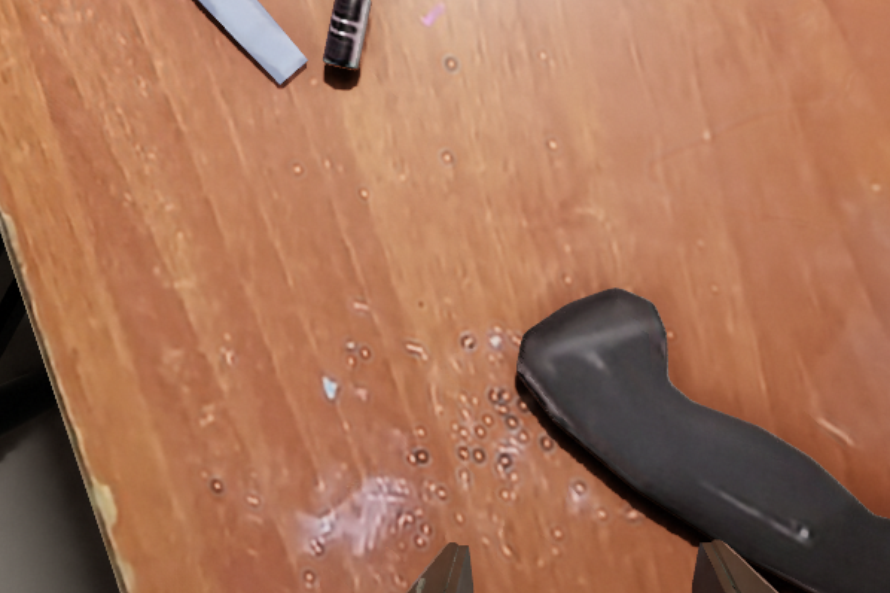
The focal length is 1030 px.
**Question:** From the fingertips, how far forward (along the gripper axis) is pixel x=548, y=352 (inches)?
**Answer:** 3.8

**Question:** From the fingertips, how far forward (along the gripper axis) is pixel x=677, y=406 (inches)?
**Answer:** 3.7

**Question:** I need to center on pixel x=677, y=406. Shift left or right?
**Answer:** right

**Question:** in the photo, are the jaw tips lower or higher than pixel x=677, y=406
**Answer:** lower

